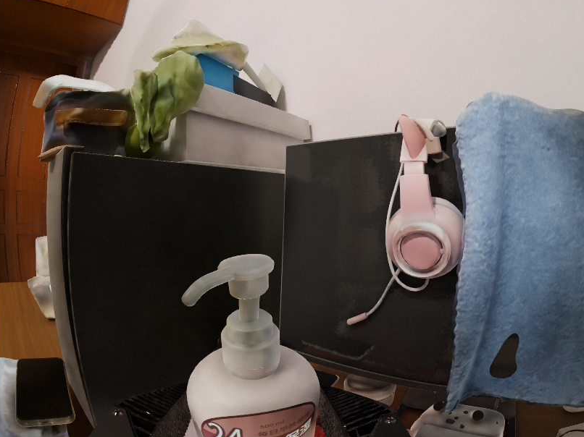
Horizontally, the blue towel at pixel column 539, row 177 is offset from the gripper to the right.
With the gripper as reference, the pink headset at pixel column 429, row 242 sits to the right.
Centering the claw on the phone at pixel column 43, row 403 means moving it 26.6 cm left and 13.8 cm down.
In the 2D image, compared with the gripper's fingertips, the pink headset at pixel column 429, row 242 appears higher.
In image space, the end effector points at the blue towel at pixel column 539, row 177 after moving up.
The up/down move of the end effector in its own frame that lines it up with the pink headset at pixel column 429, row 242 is 7.4 cm up.
